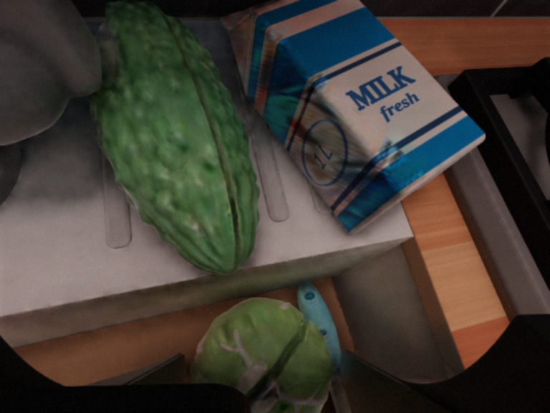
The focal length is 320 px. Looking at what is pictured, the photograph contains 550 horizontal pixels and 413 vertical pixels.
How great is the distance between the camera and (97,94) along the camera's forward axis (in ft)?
0.29

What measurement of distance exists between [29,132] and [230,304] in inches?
5.46

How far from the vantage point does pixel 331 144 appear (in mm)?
100

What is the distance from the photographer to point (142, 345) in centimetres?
17.4

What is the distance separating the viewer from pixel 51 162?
0.11m

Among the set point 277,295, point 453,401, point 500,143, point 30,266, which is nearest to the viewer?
point 453,401

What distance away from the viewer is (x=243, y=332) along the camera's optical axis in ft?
0.42

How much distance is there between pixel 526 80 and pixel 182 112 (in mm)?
147

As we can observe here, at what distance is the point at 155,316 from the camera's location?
0.18 m

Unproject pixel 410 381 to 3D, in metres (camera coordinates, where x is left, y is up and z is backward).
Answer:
(-0.037, -0.048, -0.089)

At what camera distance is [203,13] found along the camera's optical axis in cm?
14.5

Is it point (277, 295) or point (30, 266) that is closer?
point (30, 266)

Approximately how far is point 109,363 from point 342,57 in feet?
0.59

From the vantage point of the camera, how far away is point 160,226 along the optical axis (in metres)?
0.09

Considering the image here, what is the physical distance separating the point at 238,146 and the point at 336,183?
3.7 cm

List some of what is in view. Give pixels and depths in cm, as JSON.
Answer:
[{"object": "green bitter melon", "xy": [140, 120], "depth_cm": 8.1}]

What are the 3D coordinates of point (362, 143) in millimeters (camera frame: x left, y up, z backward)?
(-24, 17, -89)

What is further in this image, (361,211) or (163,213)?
(361,211)
